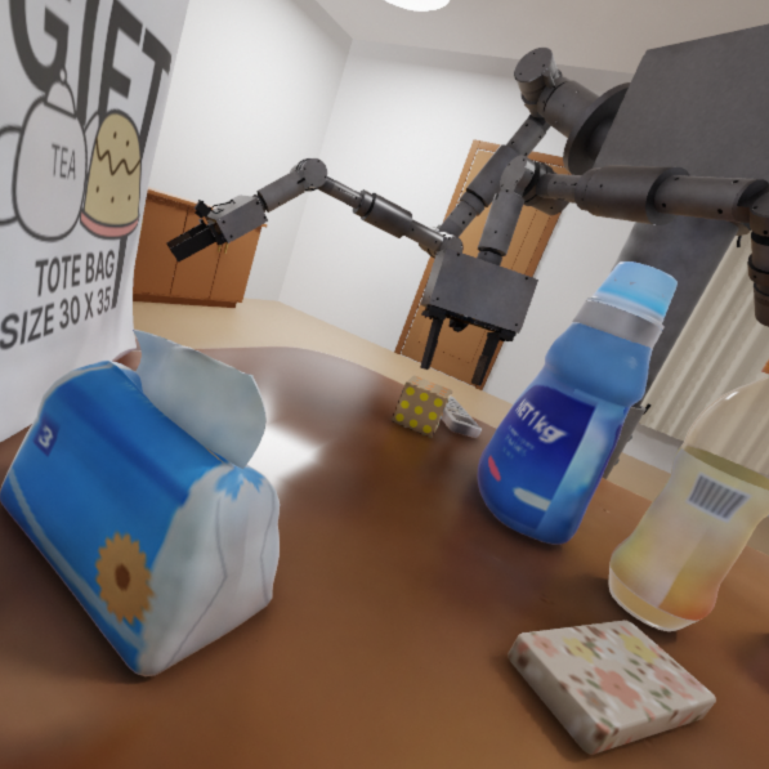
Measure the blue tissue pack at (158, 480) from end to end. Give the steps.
Actual size ≈ 15.8 cm
Endpoints: (72, 369), (259, 610)
Size in pixels = sqrt((259 - 72)^2 + (610 - 369)^2) = 305 px
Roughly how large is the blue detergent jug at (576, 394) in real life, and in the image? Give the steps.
Actual size ≈ 20.4 cm
Endpoints: (511, 528), (618, 309)
Size in pixels = sqrt((618 - 511)^2 + (528 - 309)^2) = 244 px
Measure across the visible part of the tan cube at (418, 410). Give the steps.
Actual size ≈ 7.0 cm
Endpoints: (411, 430), (431, 381)
Size in pixels = sqrt((431 - 411)^2 + (430 - 381)^2) = 53 px
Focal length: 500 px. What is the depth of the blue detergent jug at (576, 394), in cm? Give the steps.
Depth = focal length * actual size / size in pixels = 500 * 20.4 / 244 = 41.8 cm
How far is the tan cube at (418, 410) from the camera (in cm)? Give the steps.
Depth = focal length * actual size / size in pixels = 500 * 7.0 / 53 = 66.0 cm
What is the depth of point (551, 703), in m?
0.260
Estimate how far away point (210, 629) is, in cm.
22.5
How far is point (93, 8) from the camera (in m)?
0.312
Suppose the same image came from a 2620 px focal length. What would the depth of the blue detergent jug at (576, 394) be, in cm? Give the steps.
Depth = focal length * actual size / size in pixels = 2620 * 20.4 / 244 = 219.0 cm
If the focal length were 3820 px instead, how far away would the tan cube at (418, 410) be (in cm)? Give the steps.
Depth = focal length * actual size / size in pixels = 3820 * 7.0 / 53 = 504.5 cm
